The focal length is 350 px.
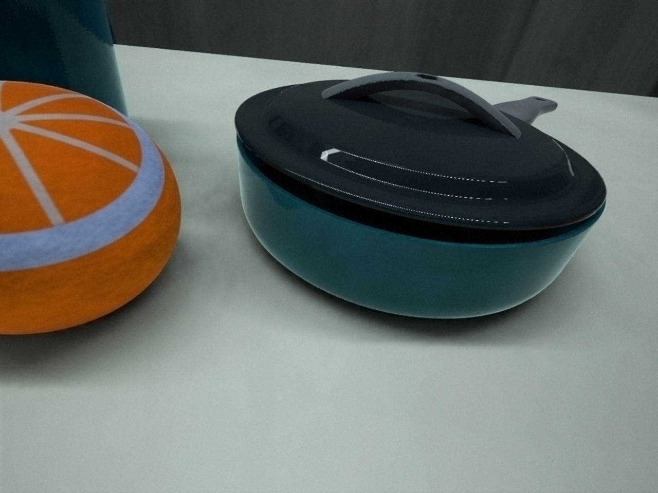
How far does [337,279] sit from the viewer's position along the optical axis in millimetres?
84

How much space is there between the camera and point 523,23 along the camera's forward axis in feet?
1.38

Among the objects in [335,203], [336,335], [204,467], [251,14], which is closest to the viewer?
[204,467]

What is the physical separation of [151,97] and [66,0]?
116 mm

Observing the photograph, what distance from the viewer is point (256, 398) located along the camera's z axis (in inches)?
2.79

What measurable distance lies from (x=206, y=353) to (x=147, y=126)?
148 mm

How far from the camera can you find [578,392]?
79 millimetres

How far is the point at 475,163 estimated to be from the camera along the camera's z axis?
81 millimetres

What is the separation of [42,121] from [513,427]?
110 millimetres

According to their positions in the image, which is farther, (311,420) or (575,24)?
(575,24)

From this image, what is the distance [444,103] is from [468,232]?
0.04m

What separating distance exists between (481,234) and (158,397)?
110 millimetres

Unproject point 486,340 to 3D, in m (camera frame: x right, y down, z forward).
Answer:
(0.040, 0.024, 0.088)

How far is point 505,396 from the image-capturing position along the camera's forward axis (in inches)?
3.02

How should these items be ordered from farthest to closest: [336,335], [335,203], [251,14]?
[251,14]
[335,203]
[336,335]

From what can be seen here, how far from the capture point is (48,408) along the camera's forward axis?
0.07 metres

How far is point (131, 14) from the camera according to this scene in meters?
0.42

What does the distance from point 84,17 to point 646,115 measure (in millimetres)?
413

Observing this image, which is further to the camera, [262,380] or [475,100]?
[475,100]

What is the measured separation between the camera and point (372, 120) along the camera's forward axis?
0.305 feet

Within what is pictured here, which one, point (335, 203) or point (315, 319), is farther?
point (335, 203)

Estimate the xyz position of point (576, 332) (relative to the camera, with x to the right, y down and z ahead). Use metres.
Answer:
(0.067, 0.023, 0.094)

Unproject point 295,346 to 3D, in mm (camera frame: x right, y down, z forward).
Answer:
(-8, 24, 82)
